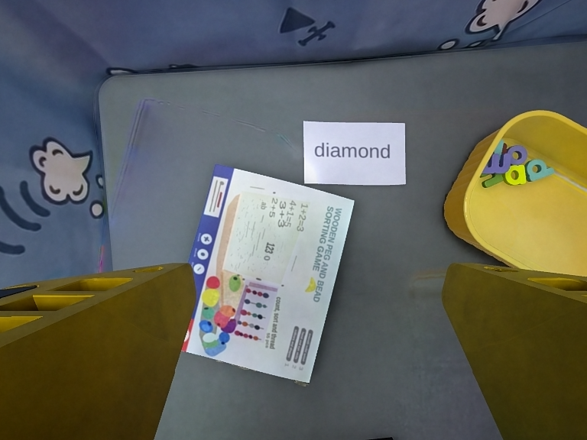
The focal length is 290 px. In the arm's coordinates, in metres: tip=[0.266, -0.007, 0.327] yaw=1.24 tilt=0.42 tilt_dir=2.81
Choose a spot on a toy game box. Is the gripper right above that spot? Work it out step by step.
Toy game box: at (266, 266)
Spot straight below the gripper: (300, 238)
Error right in the picture ≈ -0.038 m
Error up in the picture ≈ -0.031 m
Picture right, in the arm's axes = (cos(yaw), sin(yaw)) = (cos(1.24), sin(1.24)) = (0.325, 0.946)
Picture up, in the arm's axes = (-sin(yaw), cos(yaw)) = (-0.946, 0.325)
Move = error right × picture right + error up × picture up = -0.038 × (0.325, 0.946) + (-0.031) × (-0.946, 0.325) = (0.017, -0.046) m
Goal = tip + move = (0.266, -0.007) + (0.017, -0.046) = (0.283, -0.053) m
Distance to move = √(0.017² + (-0.046)²) = 0.049 m
Lined up (within 0.02 m)? 0.049 ≥ 0.02, so no
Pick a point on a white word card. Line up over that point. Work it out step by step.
White word card: at (355, 156)
Spot straight below the gripper: (300, 238)
Error right in the picture ≈ 0.068 m
Error up in the picture ≈ 0.100 m
Picture right, in the arm's axes = (cos(yaw), sin(yaw)) = (cos(1.24), sin(1.24)) = (0.325, 0.946)
Picture up, in the arm's axes = (-sin(yaw), cos(yaw)) = (-0.946, 0.325)
Move = error right × picture right + error up × picture up = 0.068 × (0.325, 0.946) + 0.100 × (-0.946, 0.325) = (-0.073, 0.097) m
Goal = tip + move = (0.266, -0.007) + (-0.073, 0.097) = (0.193, 0.090) m
Distance to move = √((-0.073)² + 0.097²) = 0.121 m
Lined up before moving (within 0.02 m)? 0.121 ≥ 0.02, so no
